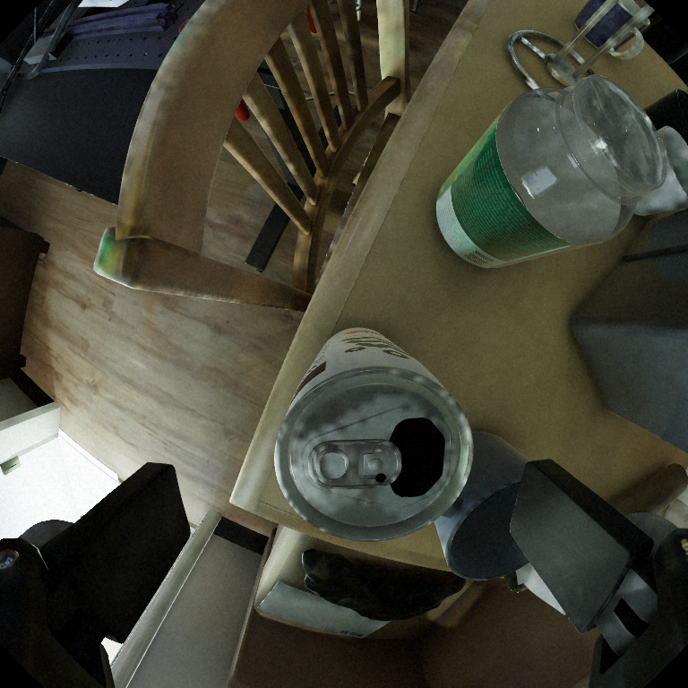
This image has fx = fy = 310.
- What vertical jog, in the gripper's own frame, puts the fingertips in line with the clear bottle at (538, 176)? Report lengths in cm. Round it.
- Up by 10 centimetres.
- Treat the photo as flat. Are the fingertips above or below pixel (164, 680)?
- Above.
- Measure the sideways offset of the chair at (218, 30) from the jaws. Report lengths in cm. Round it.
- Left by 8 centimetres.
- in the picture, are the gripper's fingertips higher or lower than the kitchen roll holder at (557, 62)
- Lower.
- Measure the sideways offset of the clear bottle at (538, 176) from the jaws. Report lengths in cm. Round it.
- Right by 7 centimetres.
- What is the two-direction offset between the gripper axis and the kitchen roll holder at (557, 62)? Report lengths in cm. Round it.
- Right by 23 centimetres, up by 32 centimetres.
